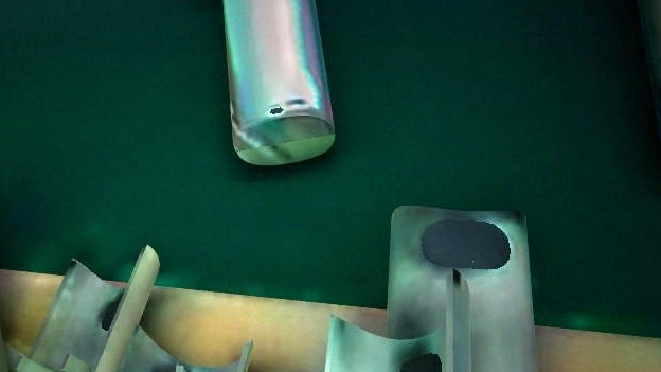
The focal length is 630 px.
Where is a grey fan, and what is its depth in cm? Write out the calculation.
Location: (263, 40)
Endpoints: (227, 66), (323, 57)
Size in pixels = sqrt((323 - 227)^2 + (66 - 57)^2) = 96 px
Physical size ≈ 3.2 cm
Depth = focal length * physical size / size in pixels = 630 * 3.2 / 96 = 21.0 cm
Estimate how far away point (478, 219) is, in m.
0.147
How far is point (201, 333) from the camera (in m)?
0.180
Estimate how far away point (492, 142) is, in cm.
20.5
